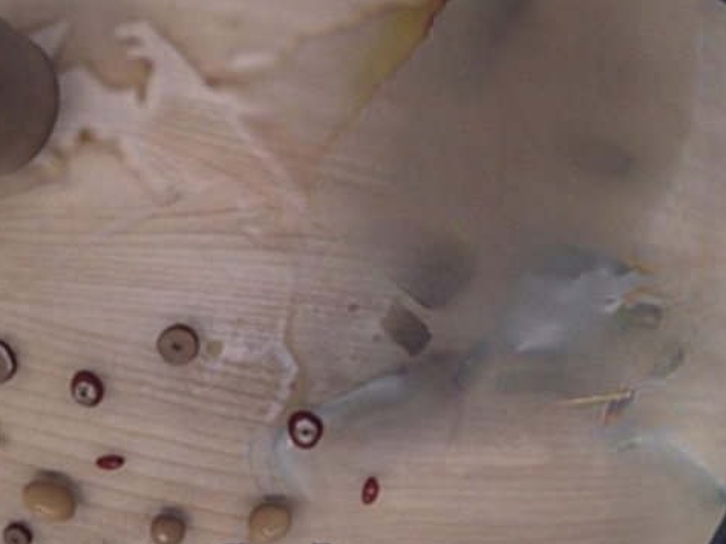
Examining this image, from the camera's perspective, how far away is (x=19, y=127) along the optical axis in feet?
0.402

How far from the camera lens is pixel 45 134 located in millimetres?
145

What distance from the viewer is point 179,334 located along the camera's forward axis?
165 millimetres

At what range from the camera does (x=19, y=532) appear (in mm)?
171

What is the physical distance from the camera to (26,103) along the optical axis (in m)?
0.122

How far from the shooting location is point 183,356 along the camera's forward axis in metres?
0.167

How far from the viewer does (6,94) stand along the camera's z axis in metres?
0.108

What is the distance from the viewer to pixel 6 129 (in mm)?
115
